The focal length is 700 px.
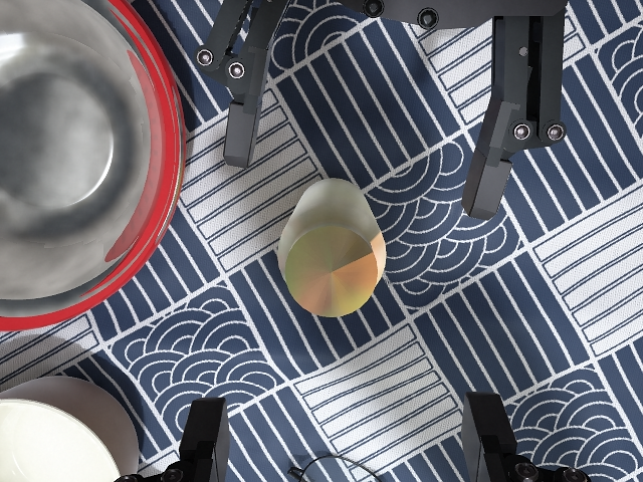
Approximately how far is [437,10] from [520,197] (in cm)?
20.6

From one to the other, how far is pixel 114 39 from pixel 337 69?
115 millimetres

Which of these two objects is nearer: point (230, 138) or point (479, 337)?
point (230, 138)

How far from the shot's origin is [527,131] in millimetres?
208

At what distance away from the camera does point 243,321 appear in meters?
0.40

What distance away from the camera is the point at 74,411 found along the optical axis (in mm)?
346

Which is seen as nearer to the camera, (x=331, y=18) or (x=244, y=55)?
(x=244, y=55)

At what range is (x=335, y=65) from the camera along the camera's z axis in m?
0.38

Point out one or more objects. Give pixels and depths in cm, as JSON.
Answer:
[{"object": "red bowl", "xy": [146, 218], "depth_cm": 34.1}]

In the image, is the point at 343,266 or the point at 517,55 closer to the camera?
the point at 517,55

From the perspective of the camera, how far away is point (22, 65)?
0.38 metres

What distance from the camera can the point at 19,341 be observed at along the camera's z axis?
0.40 meters

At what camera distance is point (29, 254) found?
37.9 centimetres

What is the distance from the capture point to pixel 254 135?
0.725 feet

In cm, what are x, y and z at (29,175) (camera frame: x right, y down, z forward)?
(-16.0, -3.6, 38.5)

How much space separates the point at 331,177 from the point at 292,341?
0.308ft

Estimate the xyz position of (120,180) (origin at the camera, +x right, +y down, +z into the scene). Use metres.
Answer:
(-0.110, -0.033, 0.384)

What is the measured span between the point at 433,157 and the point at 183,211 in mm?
140
